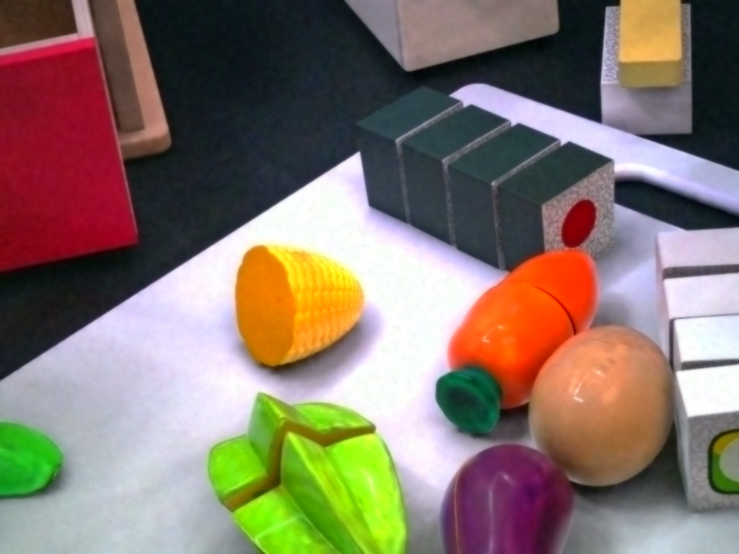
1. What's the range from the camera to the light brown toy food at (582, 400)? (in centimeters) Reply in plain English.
About 50.3 cm from the camera.
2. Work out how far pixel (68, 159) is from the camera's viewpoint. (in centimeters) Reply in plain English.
About 63.8 cm.
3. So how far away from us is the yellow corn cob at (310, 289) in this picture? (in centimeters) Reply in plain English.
Roughly 57.8 cm from the viewpoint.
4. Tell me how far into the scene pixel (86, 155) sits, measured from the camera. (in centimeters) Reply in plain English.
I'd estimate 63.8 cm.
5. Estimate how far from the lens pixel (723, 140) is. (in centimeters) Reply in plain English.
That's 69.9 cm.
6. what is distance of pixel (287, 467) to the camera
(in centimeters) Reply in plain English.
Around 49.5 cm.
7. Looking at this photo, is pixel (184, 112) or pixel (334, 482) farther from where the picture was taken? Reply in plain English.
Pixel (184, 112) is farther.
